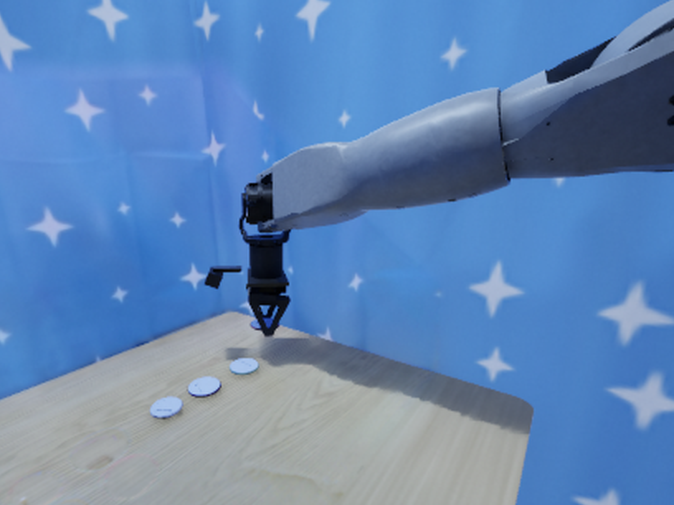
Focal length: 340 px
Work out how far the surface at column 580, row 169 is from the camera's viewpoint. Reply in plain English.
The range from the camera to the surface at column 580, row 169 is 350 millimeters.
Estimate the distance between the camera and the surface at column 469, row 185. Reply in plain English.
The distance from the camera to the surface at column 469, row 185 is 379 millimeters.
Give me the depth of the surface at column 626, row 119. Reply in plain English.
Judging by eye, the surface at column 626, row 119 is 323 millimeters from the camera.
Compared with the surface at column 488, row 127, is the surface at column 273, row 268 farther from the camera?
yes
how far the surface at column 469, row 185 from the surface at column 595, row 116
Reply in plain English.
The surface at column 469, row 185 and the surface at column 595, row 116 are 97 millimeters apart.
